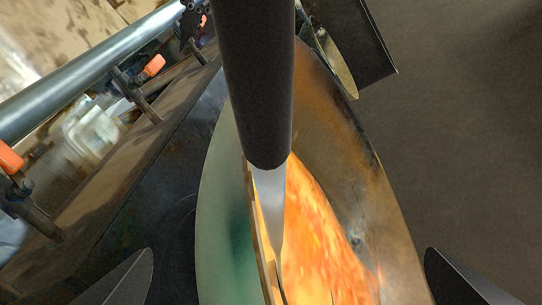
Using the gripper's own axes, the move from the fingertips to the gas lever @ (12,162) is 9 inches left, 3 inches down and 9 inches forward.
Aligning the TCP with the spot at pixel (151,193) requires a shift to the left.
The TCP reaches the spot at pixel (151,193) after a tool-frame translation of 5 inches left, 5 inches down and 11 inches forward.
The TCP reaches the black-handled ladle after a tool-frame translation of 0 inches left, 1 inch up and 2 inches forward.
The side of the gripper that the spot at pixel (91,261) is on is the left.
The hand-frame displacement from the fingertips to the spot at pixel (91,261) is 6 inches left, 6 inches down and 7 inches forward.
